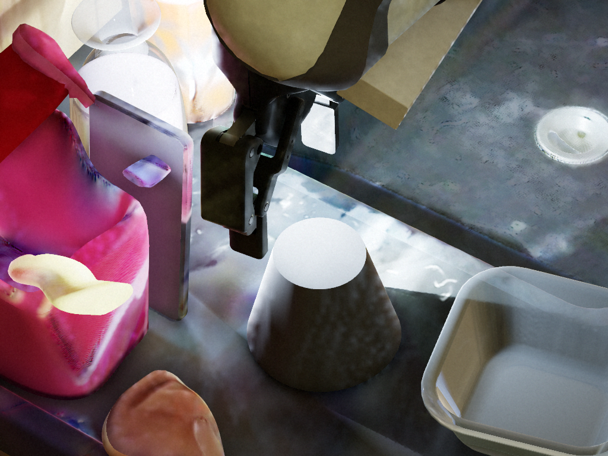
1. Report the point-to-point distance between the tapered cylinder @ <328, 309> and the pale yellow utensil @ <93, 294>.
0.6 feet
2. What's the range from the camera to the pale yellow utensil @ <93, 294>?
4.2 feet
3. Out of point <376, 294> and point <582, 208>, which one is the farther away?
point <582, 208>
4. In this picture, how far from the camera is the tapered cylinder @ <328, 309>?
4.6 feet
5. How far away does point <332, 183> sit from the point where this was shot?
5.5 feet
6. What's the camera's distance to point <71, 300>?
4.2 feet
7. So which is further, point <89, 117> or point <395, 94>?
point <89, 117>
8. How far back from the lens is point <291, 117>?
4.2 feet
